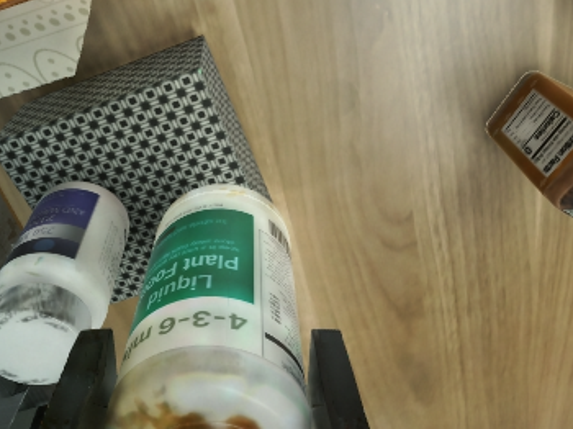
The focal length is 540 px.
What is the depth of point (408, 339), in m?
0.400
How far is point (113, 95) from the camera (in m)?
0.243
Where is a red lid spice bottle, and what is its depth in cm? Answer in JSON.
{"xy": [552, 159], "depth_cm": 25.2}
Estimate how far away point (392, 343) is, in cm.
40.1
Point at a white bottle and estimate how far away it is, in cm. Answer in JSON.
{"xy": [61, 226], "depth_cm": 22.6}
